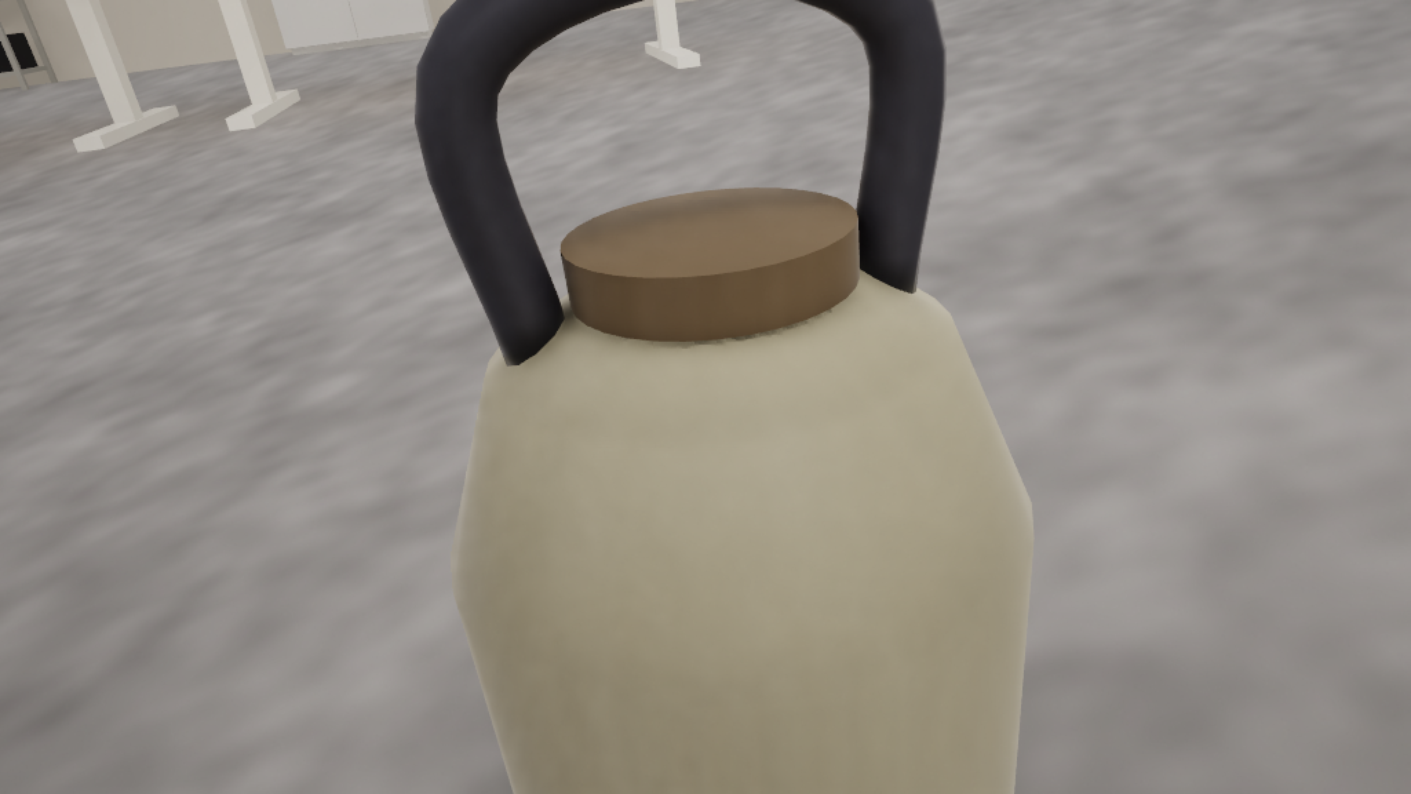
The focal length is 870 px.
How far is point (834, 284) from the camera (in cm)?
19.4
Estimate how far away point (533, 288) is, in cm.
20.3
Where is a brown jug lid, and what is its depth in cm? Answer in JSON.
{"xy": [652, 291], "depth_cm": 18.4}
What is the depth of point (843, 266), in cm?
19.6
